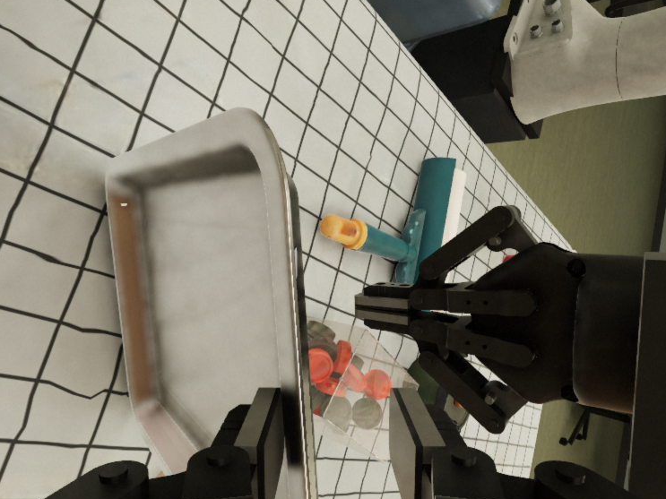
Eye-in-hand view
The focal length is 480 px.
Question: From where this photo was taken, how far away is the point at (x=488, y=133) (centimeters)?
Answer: about 83.6 cm

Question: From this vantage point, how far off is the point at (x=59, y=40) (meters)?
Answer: about 0.295 m

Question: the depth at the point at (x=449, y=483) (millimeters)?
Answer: about 85 mm

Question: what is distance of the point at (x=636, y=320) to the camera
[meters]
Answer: about 0.199 m

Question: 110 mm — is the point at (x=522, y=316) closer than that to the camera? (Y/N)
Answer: N

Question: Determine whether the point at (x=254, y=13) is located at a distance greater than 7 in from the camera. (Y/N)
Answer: Y

